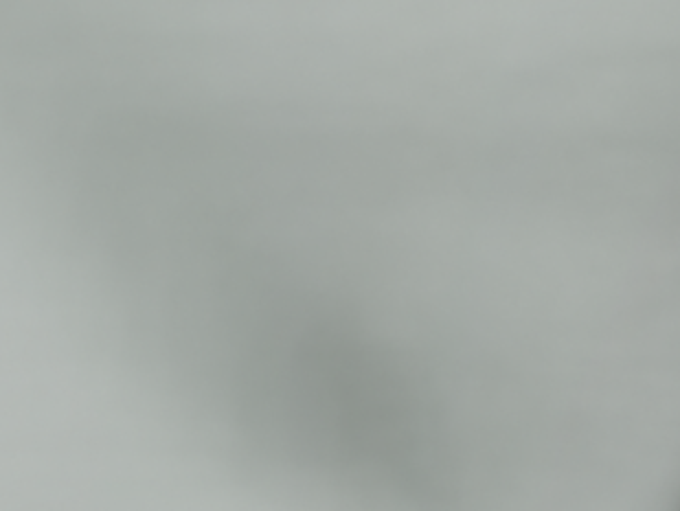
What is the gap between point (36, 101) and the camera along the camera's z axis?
9.69 inches

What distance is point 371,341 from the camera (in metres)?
0.283

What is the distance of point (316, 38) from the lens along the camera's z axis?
0.236 m

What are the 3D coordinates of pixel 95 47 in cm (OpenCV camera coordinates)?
(-4.8, -4.1, 23.8)

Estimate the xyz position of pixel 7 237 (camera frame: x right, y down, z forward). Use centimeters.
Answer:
(-7.2, -0.4, 26.7)

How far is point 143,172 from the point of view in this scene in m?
0.256

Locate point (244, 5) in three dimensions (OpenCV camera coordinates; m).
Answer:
(-0.018, -0.048, 0.232)

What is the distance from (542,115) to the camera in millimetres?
245

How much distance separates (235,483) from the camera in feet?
1.028

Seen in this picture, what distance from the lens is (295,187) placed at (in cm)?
25.7

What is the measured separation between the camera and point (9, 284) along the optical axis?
0.902 feet

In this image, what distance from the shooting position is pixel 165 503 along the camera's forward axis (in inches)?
12.53
